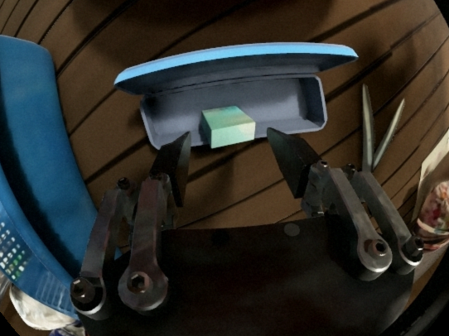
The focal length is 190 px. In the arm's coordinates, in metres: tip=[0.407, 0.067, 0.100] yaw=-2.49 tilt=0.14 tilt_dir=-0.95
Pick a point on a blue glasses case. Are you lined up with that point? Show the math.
Blue glasses case: pixel (177, 96)
Where the gripper would land: (225, 120)
Gap right in the image ~ -0.042 m
Gap up in the image ~ 0.026 m
Image right, in the arm's axes = (cos(yaw), sin(yaw)) = (cos(-2.49), sin(-2.49)) = (-0.795, -0.606)
Image up, in the arm's axes = (-sin(yaw), cos(yaw)) = (0.606, -0.795)
Move = gap right * image right + gap up * image up = -0.042 * (-0.795, -0.606) + 0.026 * (0.606, -0.795) = (0.049, 0.005) m
New position = tip + move = (0.407, 0.067) + (0.049, 0.005) = (0.456, 0.072) m
Length of the move = sqrt(0.049**2 + 0.005**2) = 0.049 m
Lined up (within 0.02 m)? 0.049 >= 0.02, so no
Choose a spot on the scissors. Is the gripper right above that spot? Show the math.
Scissors: pixel (371, 157)
Where the gripper would land: (225, 120)
Gap right in the image ~ 0.192 m
Gap up in the image ~ -0.050 m
Image right, in the arm's axes = (cos(yaw), sin(yaw)) = (cos(-2.49), sin(-2.49)) = (-0.795, -0.606)
Image up, in the arm's axes = (-sin(yaw), cos(yaw)) = (0.606, -0.795)
Move = gap right * image right + gap up * image up = 0.192 * (-0.795, -0.606) + (-0.050) * (0.606, -0.795) = (-0.183, -0.077) m
New position = tip + move = (0.407, 0.067) + (-0.183, -0.077) = (0.224, -0.010) m
Length of the move = sqrt((-0.183)**2 + (-0.077)**2) = 0.199 m
Lined up (within 0.02 m)? 0.199 >= 0.02, so no
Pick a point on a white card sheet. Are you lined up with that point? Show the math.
White card sheet: pixel (432, 157)
Where the gripper would land: (225, 120)
Gap right in the image ~ 0.431 m
Gap up in the image ~ -0.070 m
Image right, in the arm's axes = (cos(yaw), sin(yaw)) = (cos(-2.49), sin(-2.49)) = (-0.795, -0.606)
Image up, in the arm's axes = (-sin(yaw), cos(yaw)) = (0.606, -0.795)
Move = gap right * image right + gap up * image up = 0.431 * (-0.795, -0.606) + (-0.070) * (0.606, -0.795) = (-0.385, -0.206) m
New position = tip + move = (0.407, 0.067) + (-0.385, -0.206) = (0.022, -0.139) m
Length of the move = sqrt((-0.385)**2 + (-0.206)**2) = 0.437 m
Lined up (within 0.02 m)? 0.437 >= 0.02, so no
